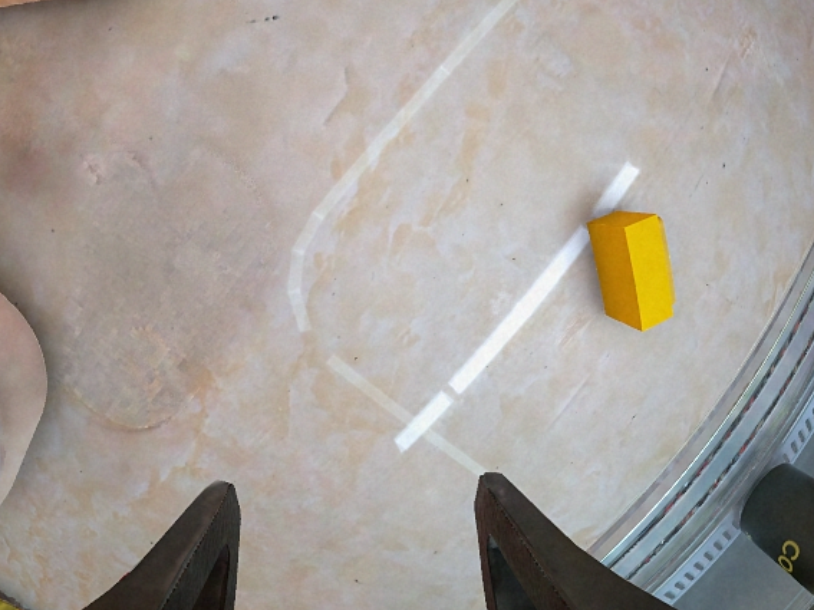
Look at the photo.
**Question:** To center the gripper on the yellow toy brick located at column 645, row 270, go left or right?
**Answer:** right

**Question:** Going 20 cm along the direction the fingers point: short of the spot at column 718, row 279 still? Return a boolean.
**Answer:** false

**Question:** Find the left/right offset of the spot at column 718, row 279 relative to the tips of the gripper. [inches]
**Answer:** right 8.2 in

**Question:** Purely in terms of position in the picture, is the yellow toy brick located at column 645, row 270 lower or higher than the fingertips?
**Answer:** higher

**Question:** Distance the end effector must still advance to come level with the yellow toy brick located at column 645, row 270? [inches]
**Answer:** 3.5 in

